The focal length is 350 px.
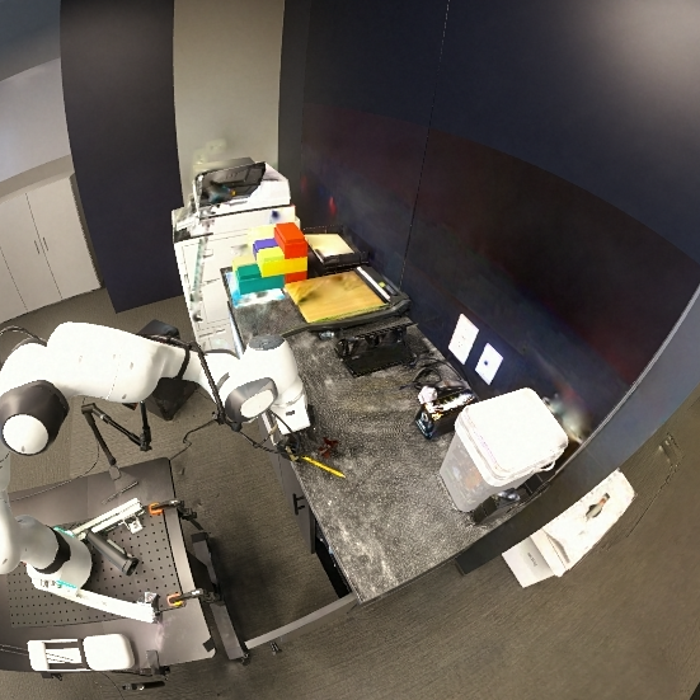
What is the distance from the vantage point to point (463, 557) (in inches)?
53.85

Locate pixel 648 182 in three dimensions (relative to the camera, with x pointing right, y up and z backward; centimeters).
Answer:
(56.5, 32.6, -43.6)

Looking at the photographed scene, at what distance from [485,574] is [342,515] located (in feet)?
3.77

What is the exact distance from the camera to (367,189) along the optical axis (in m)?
1.38

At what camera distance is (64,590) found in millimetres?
515

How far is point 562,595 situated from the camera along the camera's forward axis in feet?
4.09

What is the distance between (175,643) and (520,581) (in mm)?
1553

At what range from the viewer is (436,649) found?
1099mm

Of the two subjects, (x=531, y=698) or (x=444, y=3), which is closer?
(x=444, y=3)

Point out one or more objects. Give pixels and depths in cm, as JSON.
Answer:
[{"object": "orange-red block", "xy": [290, 244], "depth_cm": 132.9}, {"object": "plastic bucket", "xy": [466, 492], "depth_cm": 74.2}, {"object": "colorful toy building blocks", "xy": [253, 273], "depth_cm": 135.7}]

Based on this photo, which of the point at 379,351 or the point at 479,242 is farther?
the point at 379,351

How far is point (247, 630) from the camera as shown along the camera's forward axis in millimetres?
1117

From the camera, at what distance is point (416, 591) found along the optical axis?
4.314 ft

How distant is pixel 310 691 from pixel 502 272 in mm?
1722

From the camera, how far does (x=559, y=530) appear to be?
44.86 inches

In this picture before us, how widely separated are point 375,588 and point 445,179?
1.12 meters

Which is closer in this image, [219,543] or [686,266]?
[686,266]

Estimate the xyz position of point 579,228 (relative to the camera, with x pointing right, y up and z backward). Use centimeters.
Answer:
(50.4, 27.3, -62.0)
